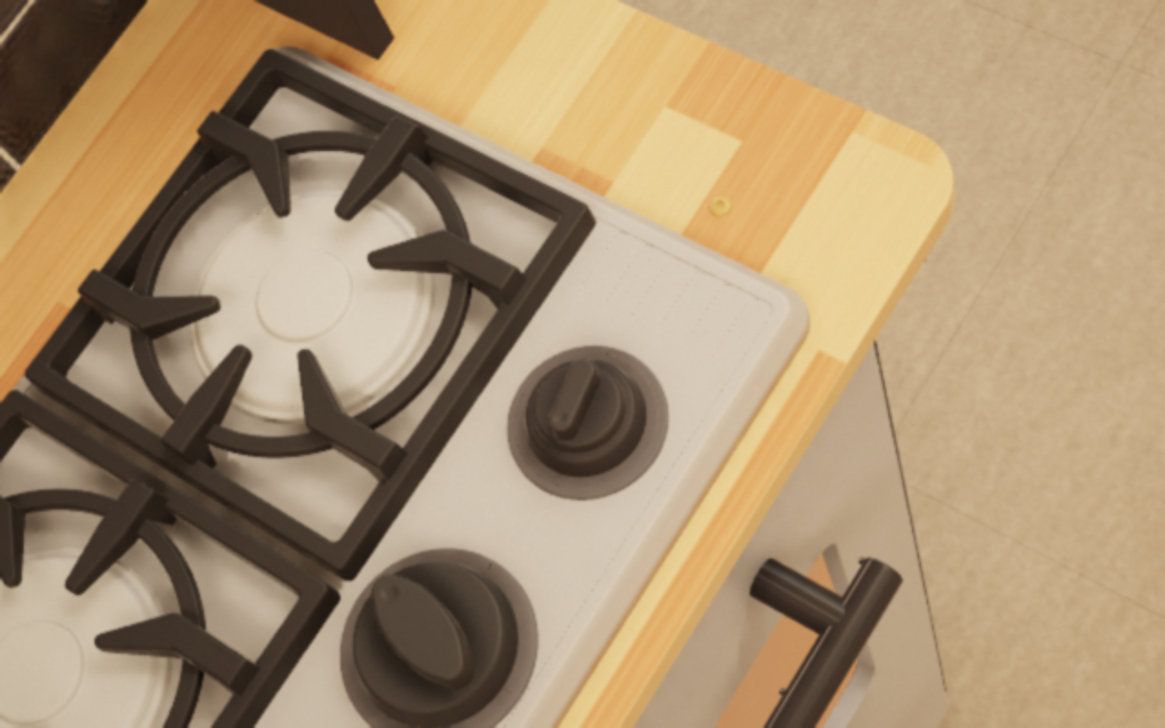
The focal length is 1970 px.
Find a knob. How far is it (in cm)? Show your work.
Pixel: (448, 643)
Edges: (353, 644), (516, 644)
Apparent size = 516 - 353 = 163 px
True size: about 4.6 cm
Depth = focal length * true size / apparent size = 1970 * 4.6 / 163 = 55.6 cm
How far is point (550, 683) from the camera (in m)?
0.551
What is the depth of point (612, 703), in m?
0.557
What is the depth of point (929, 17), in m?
1.243
